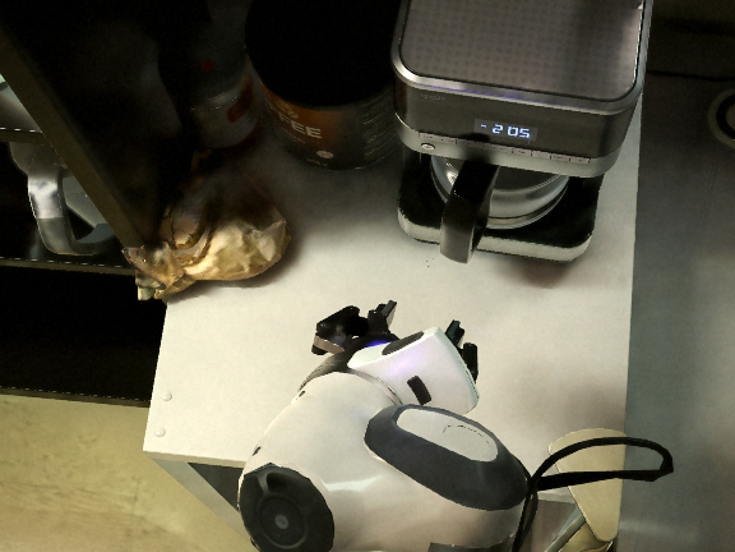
the spot at pixel (692, 368) depth (m):
1.41
the spot at pixel (31, 270) observed depth (m):
2.18
the crumpled bag @ (204, 224) depth (m):
1.29
the small jar @ (246, 128) distance to camera (m):
1.33
the spot at pixel (565, 405) distance to camera (m):
1.27
depth gap the spot at pixel (96, 467) vs the spot at pixel (609, 107) (m):
1.15
closer to camera (the spot at pixel (252, 330) vs the spot at pixel (276, 460)):
spot at pixel (276, 460)
